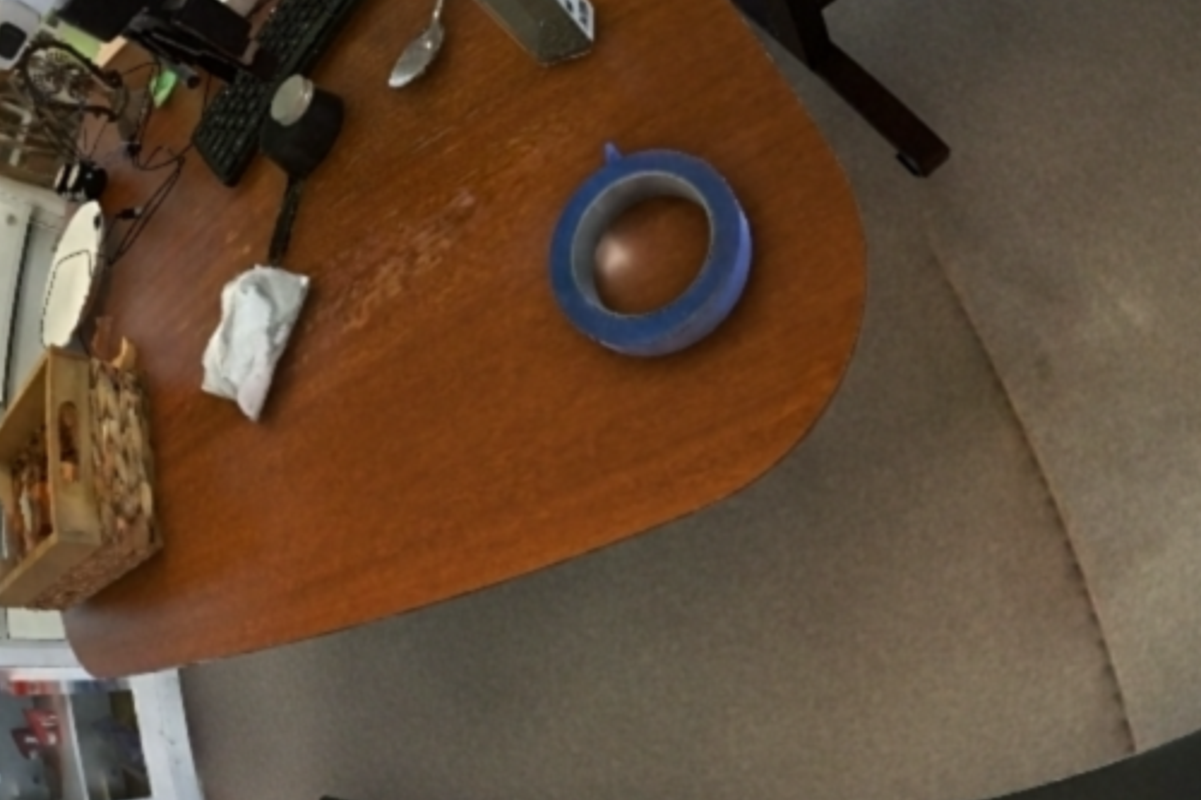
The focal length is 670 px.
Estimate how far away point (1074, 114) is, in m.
0.92
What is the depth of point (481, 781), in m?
1.10
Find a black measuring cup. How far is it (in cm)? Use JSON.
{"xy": [318, 123], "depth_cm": 51.5}
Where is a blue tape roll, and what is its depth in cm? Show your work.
Location: (680, 320)
Endpoints: (594, 338), (709, 166)
Size in pixels = sqrt((709 - 594)^2 + (338 - 166)^2) = 207 px
True size ≈ 10.6 cm
Distance from the camera = focal length * true size / size in pixels = 670 * 10.6 / 207 = 34.3 cm
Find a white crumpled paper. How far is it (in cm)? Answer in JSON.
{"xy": [231, 351], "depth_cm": 44.5}
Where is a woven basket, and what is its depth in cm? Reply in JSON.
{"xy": [82, 428], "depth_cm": 50.1}
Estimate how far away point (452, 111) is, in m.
0.47
